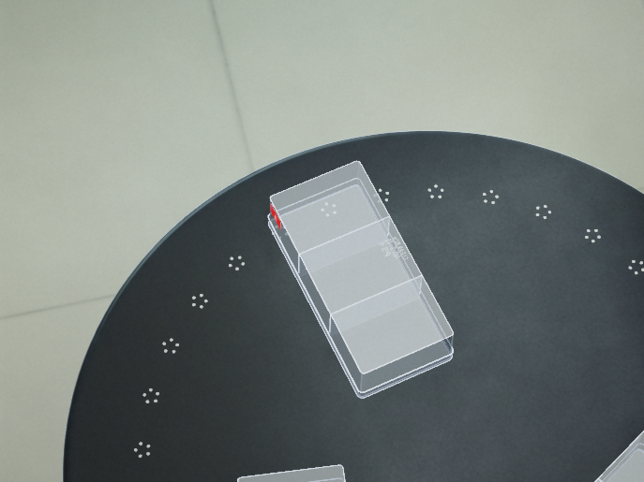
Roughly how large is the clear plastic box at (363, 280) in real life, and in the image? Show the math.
Actual size ≈ 21.2 cm
Opposite edges: (311, 179), (411, 371)
Size in the image = √((411 − 311)² + (371 − 179)²) = 216 px
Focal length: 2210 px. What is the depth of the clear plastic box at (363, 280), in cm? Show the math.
Depth = focal length × actual size ÷ size in the image = 2210 × 21.2 ÷ 216 = 216.9 cm
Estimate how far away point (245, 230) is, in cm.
215.8
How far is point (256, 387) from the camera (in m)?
2.084
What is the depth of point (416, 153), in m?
2.202
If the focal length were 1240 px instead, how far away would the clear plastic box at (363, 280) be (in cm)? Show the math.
Depth = focal length × actual size ÷ size in the image = 1240 × 21.2 ÷ 216 = 121.7 cm
